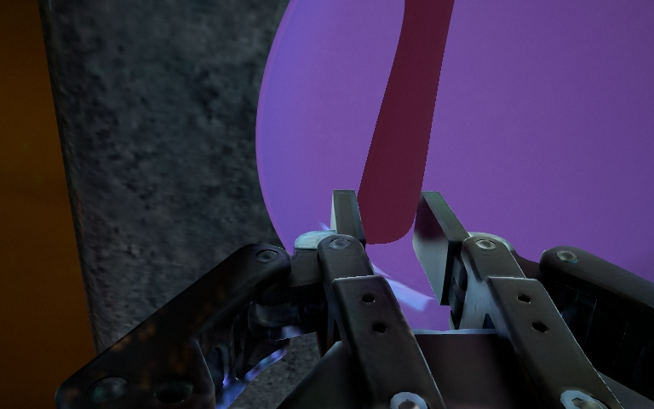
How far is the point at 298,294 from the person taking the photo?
0.119m

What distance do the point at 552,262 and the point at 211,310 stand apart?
80mm

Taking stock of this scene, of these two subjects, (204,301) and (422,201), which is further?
(422,201)

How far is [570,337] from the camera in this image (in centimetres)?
8.7

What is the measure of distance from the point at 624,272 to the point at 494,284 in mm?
38

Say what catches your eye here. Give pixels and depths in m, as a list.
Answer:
- maroon plastic knife (421,60): 0.121 m

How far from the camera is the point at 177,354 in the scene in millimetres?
86

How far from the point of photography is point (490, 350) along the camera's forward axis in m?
0.093

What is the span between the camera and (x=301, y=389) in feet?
0.276

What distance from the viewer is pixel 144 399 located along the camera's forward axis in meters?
0.077

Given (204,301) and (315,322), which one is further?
(315,322)

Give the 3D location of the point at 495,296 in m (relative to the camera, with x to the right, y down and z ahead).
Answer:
(0.033, 0.018, 0.099)

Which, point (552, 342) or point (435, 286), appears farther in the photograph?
point (435, 286)

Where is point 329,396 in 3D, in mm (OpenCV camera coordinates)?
(0, 32, 82)

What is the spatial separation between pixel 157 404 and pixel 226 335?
2.7cm

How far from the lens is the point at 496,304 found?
0.097m

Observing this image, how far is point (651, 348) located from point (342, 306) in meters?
0.073

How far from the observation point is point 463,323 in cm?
12.2
